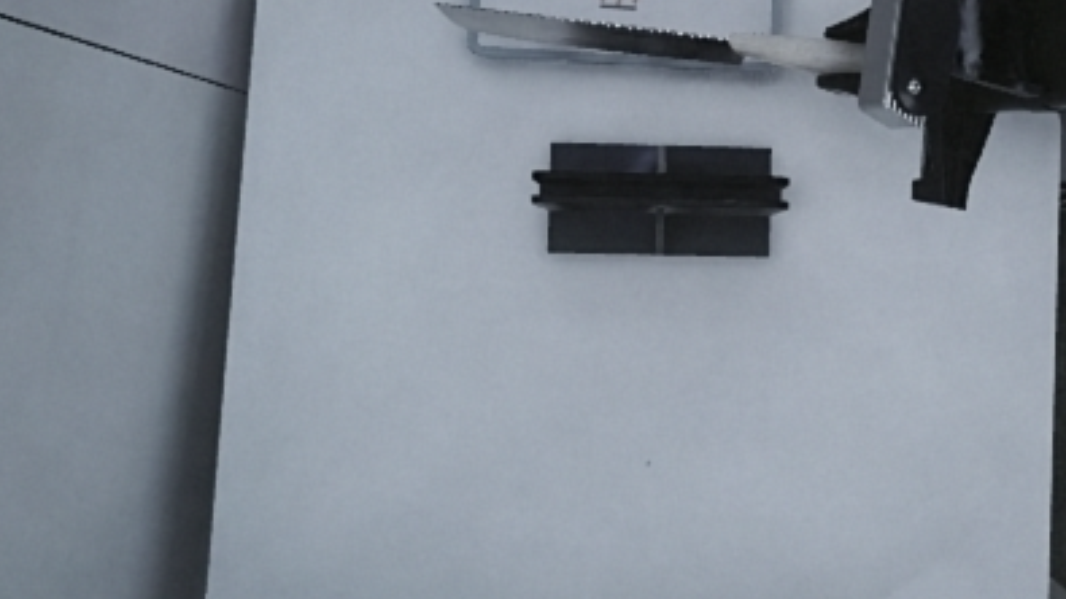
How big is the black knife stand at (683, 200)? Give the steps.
Real span ≈ 15.5 cm
Edge pixels: (531, 196), (787, 203)
Span in pixels = √((787 − 531)² + (203 − 196)²) = 256 px
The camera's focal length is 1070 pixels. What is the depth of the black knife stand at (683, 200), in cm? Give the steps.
Distance = focal length × real span ÷ span in pixels = 1070 × 15.5 ÷ 256 = 64.8 cm
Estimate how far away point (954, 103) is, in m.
0.492
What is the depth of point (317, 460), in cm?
74.8
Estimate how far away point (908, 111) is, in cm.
42.1
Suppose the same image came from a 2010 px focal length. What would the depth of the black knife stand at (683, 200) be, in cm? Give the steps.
Distance = focal length × real span ÷ span in pixels = 2010 × 15.5 ÷ 256 = 121.7 cm
